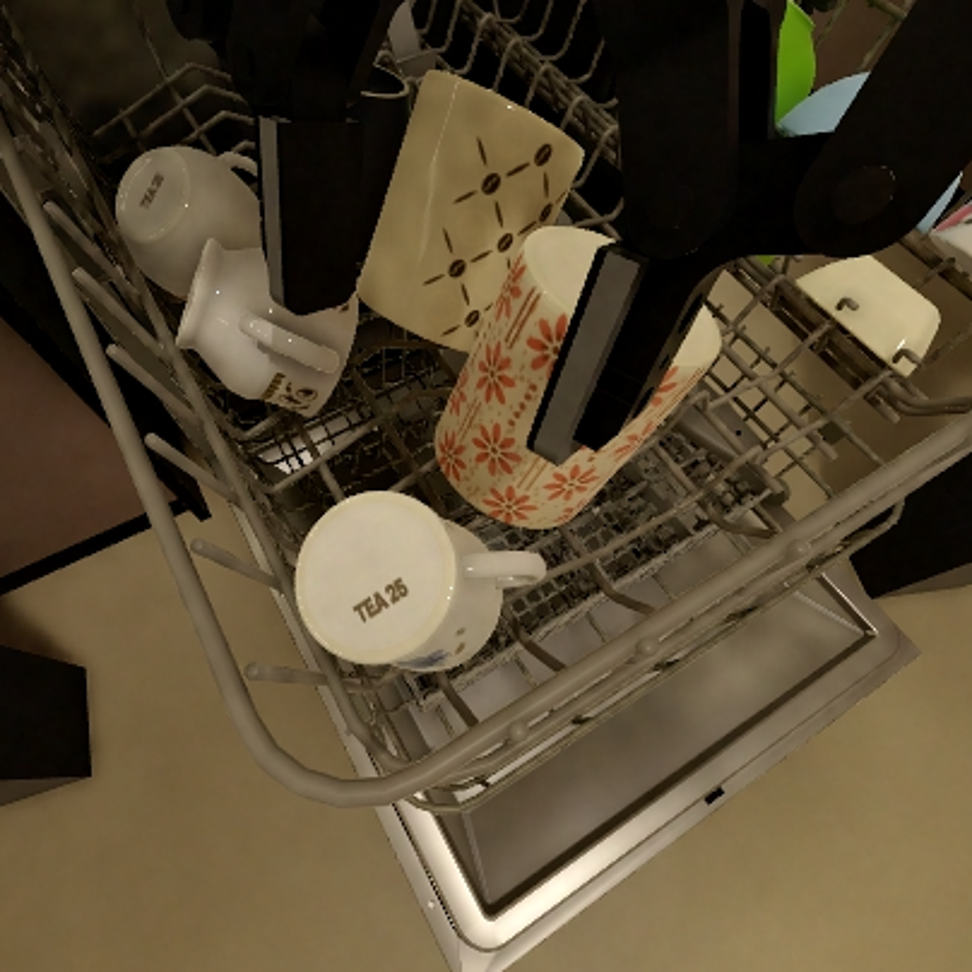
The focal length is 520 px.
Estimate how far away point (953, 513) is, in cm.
62.0
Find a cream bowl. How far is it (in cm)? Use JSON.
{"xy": [888, 328], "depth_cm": 25.1}
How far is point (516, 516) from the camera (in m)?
0.227
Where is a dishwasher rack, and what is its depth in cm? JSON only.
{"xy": [787, 549], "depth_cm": 13.6}
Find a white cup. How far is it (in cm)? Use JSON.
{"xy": [451, 590], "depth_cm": 15.6}
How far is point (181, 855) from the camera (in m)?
0.624
